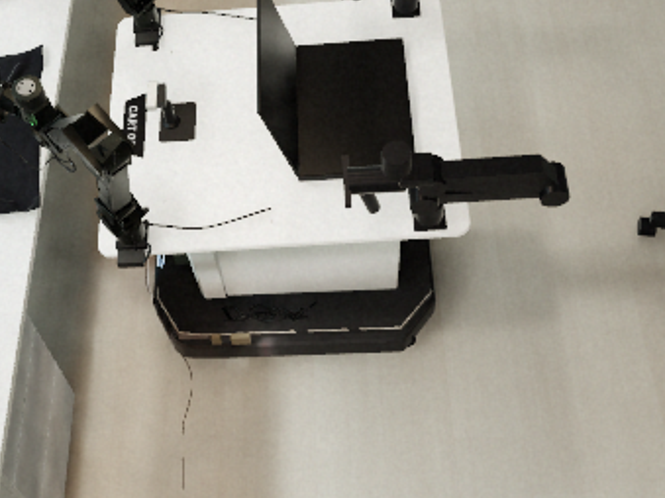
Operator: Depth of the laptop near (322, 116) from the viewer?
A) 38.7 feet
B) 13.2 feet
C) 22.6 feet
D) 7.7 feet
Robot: D)
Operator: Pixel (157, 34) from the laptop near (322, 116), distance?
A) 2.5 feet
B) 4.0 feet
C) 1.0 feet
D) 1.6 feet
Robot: D)
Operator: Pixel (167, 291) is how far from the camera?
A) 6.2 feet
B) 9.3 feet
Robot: B)
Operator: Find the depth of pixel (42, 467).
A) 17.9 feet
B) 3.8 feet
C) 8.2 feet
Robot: C)
